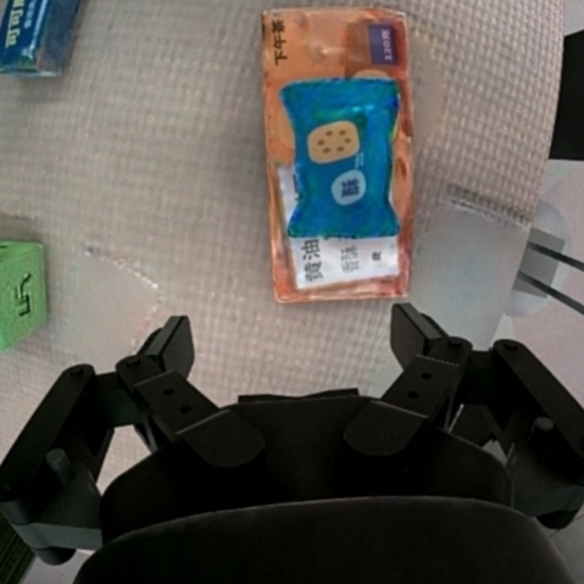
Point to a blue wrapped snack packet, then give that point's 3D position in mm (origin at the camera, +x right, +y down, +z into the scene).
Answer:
(360, 118), at (40, -101, 191)

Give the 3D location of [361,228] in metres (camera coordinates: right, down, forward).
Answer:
(0.044, -0.041, 0.225)

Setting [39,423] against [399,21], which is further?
[399,21]

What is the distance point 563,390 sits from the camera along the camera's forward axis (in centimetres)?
7.4

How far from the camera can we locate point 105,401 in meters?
0.097

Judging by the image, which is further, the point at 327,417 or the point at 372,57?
the point at 372,57

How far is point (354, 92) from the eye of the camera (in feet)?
0.632

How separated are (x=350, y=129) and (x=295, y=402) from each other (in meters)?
0.166

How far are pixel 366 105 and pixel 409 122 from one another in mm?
37

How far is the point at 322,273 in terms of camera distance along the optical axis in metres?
0.243

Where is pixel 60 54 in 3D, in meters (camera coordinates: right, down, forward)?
(-0.185, -0.189, 0.201)

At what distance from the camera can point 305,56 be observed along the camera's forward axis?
0.195 metres

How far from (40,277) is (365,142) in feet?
0.931

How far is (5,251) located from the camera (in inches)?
8.91

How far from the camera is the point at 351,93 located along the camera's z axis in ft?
0.632

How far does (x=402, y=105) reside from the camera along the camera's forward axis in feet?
0.676

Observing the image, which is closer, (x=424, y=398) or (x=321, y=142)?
(x=424, y=398)

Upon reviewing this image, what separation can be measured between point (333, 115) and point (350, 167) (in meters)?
0.034
